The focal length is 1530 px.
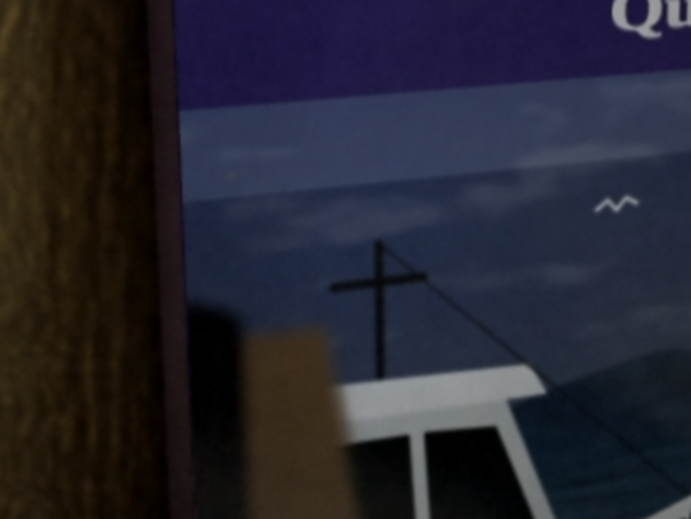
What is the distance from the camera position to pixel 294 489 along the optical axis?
0.16 m

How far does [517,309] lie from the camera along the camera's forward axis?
0.16 m

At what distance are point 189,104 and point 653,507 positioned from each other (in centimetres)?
7.1

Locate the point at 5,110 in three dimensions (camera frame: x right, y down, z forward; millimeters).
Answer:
(-34, -15, 149)

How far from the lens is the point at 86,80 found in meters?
0.15

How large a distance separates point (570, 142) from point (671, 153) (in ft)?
0.04

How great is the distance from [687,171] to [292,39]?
47 mm

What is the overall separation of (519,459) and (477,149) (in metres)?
0.04

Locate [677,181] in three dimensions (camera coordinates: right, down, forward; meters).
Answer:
(0.035, -0.008, 0.165)

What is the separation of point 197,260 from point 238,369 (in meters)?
0.01

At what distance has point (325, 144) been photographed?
149mm

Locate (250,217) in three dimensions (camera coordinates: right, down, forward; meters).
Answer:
(-0.009, -0.004, 0.148)

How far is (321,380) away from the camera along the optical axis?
155 millimetres

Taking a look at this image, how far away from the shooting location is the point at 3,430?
158 millimetres

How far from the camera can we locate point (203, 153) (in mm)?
145

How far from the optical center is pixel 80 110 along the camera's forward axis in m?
0.15

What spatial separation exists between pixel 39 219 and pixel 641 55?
6.4 centimetres

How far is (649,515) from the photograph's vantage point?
6.84 inches
